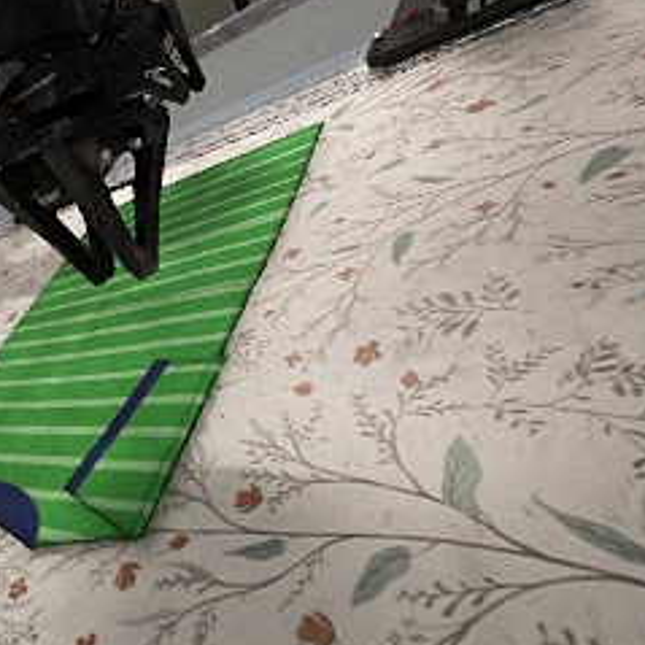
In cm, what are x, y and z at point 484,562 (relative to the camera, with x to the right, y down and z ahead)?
(5.6, 9.1, 20.2)

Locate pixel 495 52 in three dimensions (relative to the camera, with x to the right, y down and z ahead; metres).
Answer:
(0.128, -0.214, 0.524)

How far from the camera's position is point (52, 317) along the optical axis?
1.642ft

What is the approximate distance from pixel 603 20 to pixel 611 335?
1.058 feet

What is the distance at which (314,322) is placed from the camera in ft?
1.127

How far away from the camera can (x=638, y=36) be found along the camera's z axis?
1.461 feet

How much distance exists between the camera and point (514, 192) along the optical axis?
366 millimetres

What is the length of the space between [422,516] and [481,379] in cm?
7.5

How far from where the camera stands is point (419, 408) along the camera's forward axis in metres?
0.265

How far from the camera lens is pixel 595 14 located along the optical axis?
49.7 cm

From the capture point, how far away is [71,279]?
552 millimetres

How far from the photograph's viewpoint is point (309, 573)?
217mm

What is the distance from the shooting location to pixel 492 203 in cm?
36.6

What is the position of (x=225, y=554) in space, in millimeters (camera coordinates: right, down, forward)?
(-48, 113, 236)
